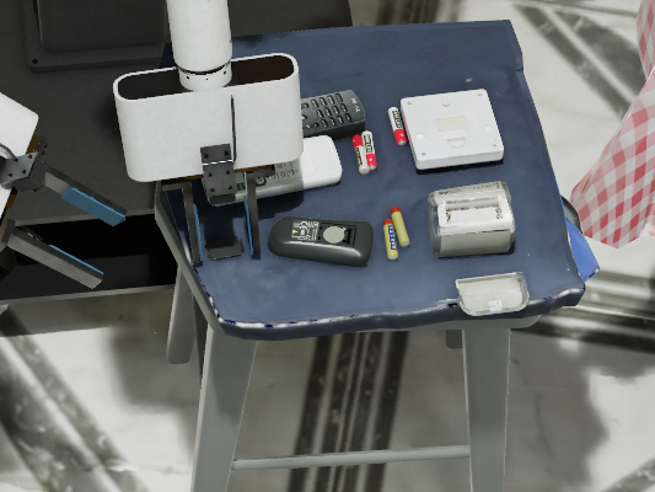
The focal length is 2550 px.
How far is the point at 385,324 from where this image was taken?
2351 millimetres

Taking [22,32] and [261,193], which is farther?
[22,32]

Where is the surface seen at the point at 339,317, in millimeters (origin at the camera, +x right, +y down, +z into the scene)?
(11, 66, 2330)

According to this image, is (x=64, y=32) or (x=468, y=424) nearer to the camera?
(x=468, y=424)

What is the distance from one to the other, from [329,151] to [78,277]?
0.350 meters

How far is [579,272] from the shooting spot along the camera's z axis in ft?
7.949

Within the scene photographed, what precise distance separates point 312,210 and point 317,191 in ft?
0.080

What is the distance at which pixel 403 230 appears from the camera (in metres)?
2.378

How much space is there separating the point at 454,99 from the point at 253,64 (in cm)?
27.5

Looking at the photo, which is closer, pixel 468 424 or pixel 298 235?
pixel 298 235

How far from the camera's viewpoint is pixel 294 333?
2.342 m

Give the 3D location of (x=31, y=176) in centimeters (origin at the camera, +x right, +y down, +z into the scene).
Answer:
(-24.6, -5.8, 212.2)

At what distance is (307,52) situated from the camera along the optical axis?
253.2cm

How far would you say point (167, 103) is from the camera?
2.235m

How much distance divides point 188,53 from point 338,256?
0.263 meters

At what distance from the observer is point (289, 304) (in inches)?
92.10

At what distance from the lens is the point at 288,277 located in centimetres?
235.9
